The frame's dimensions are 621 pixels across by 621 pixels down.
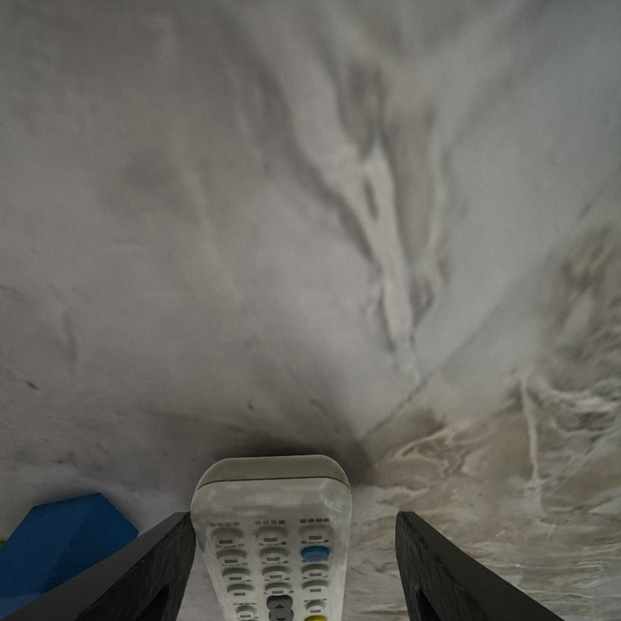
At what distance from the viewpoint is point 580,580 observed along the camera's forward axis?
0.516 ft

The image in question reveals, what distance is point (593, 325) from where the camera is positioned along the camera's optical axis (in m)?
0.085

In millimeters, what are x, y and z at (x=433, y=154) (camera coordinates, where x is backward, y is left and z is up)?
(-64, -27, 34)

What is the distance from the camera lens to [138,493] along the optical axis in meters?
0.114

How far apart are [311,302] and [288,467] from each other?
2.02 inches

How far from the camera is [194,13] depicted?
53mm

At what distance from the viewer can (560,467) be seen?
0.372 feet

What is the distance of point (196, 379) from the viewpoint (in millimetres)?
90

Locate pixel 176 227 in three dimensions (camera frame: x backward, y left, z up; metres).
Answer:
(-0.069, 0.032, 0.020)

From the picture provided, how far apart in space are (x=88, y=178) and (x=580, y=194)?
11.1 centimetres

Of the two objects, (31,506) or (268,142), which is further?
(31,506)

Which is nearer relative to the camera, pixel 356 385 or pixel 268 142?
pixel 268 142

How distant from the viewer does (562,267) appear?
76mm

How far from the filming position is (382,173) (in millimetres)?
65

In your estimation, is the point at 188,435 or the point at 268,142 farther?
the point at 188,435

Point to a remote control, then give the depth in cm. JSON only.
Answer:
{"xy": [251, 514], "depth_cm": 8.1}

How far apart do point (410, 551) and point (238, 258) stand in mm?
95

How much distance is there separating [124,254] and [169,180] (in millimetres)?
22
